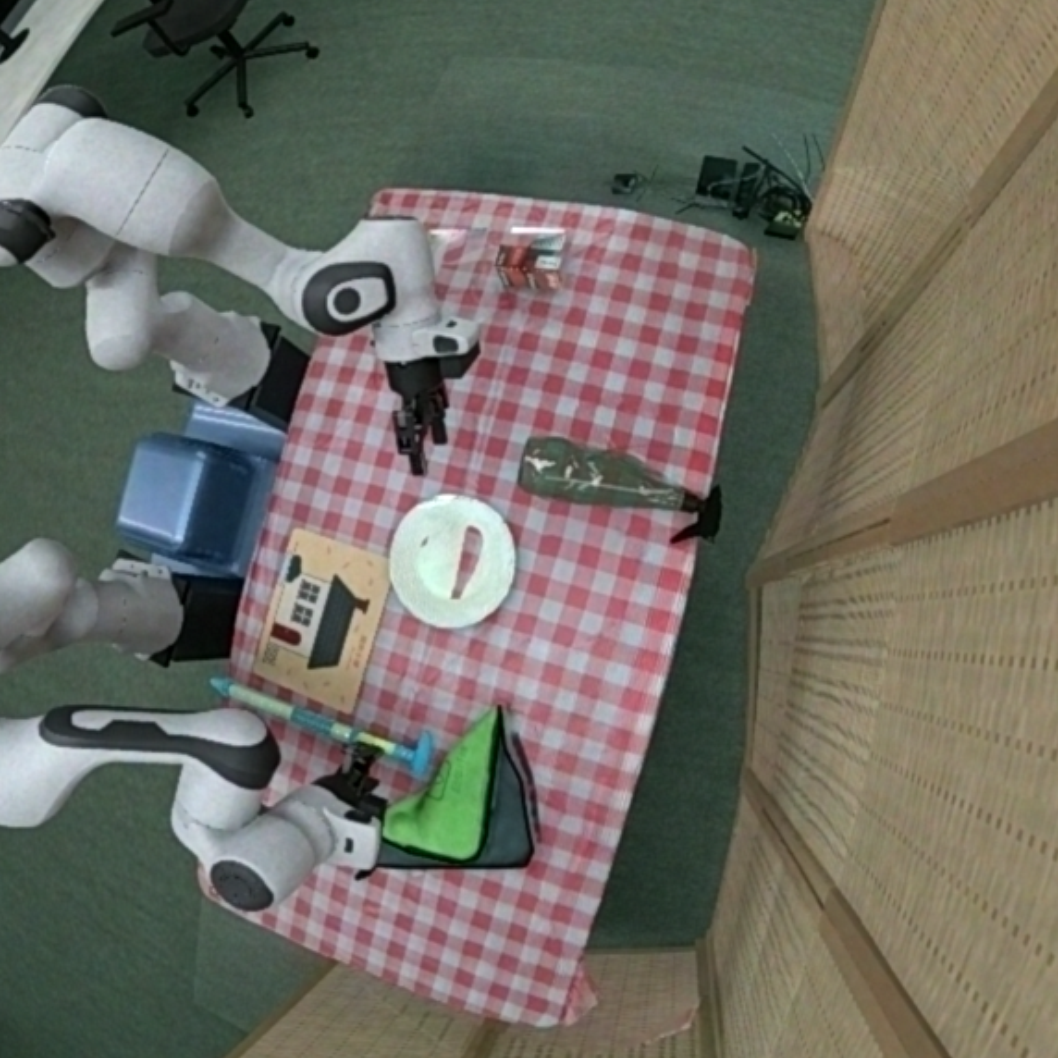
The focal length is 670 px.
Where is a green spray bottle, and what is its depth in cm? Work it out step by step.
Pixel: (568, 465)
Edge pixels: (521, 456), (668, 510)
Size in the image = sqrt((668 - 521)**2 + (510 - 456)**2) = 157 px
True size ~ 22.8 cm
Distance from the camera = focal length * true size / size in the image = 670 * 22.8 / 157 = 97.3 cm
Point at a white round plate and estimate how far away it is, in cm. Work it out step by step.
Pixel: (422, 589)
Edge pixels: (406, 606), (498, 514)
Size in the image = sqrt((498 - 406)**2 + (606 - 514)**2) = 130 px
True size ~ 20.3 cm
Distance from the camera = focal length * true size / size in the image = 670 * 20.3 / 130 = 104.6 cm
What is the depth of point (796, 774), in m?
1.090
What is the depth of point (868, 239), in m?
1.187
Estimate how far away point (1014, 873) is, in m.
0.366
